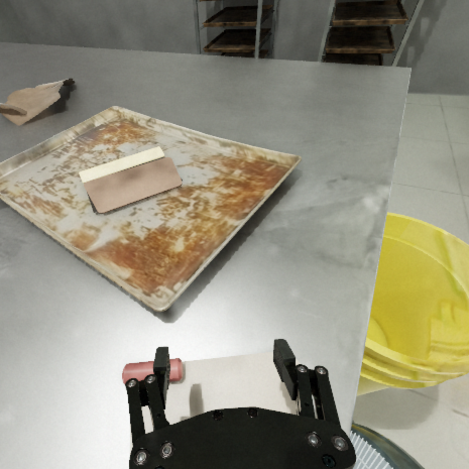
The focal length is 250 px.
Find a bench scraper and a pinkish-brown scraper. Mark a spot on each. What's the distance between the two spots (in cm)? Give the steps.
Bench scraper: pixel (102, 171), depth ≈ 43.7 cm
Pinkish-brown scraper: pixel (123, 185), depth ≈ 41.3 cm
Gap across the image ≈ 5.2 cm
Depth gap = 43.7 - 41.3 = 2.4 cm
Distance = sqrt(gap across the image^2 + depth gap^2) = sqrt(5.2^2 + 2.4^2) = 5.7 cm
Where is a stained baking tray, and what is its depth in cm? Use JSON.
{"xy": [163, 233], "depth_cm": 34.4}
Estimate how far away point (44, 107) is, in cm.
63.3
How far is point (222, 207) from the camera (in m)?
0.364
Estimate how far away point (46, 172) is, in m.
0.464
